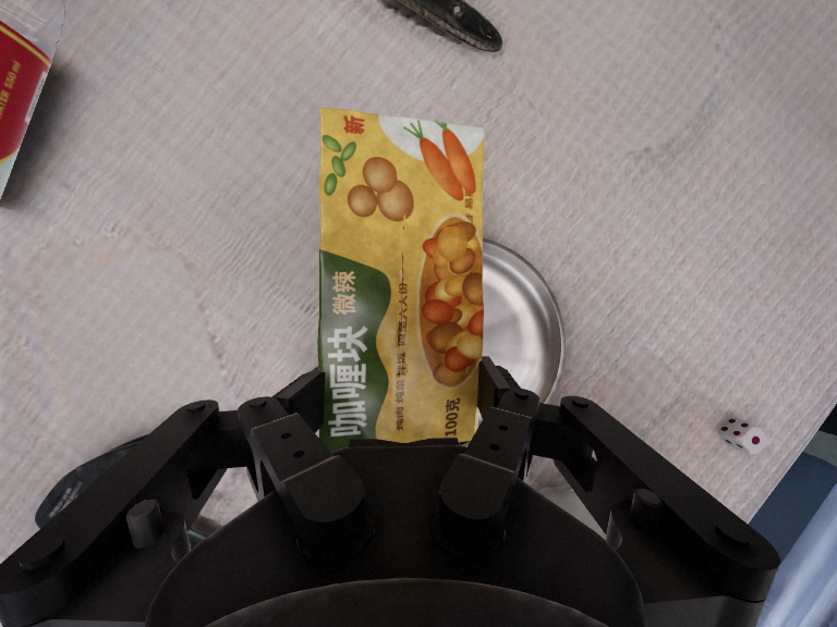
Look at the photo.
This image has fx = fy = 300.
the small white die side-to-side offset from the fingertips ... right: 22.5 cm
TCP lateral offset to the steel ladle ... right: 3.5 cm
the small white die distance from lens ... 19.7 cm
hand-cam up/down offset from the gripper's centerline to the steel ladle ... up: 20.1 cm
